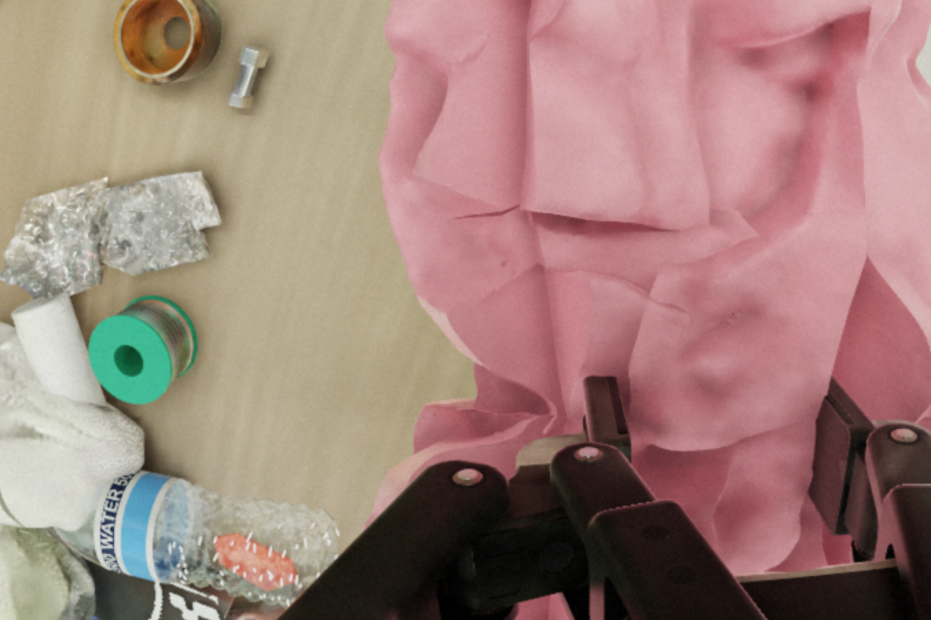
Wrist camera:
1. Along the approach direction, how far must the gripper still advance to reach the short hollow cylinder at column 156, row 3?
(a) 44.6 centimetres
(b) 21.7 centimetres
b
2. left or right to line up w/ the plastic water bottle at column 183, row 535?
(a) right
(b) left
b
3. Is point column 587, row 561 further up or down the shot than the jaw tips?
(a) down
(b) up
a
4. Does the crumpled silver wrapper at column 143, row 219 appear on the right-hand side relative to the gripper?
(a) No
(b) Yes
a
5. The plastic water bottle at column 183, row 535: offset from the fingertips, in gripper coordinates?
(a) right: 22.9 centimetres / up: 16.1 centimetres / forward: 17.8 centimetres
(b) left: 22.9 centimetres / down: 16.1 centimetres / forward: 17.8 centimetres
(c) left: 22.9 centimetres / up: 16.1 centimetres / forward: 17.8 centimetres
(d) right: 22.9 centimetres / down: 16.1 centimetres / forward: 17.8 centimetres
b
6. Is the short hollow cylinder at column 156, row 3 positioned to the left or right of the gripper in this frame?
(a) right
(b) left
b
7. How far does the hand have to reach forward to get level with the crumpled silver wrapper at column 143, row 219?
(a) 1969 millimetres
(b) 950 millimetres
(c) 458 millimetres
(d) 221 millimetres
d
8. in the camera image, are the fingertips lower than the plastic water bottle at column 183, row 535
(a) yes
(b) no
b
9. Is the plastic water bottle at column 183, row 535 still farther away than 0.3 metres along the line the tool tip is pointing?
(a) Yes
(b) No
b
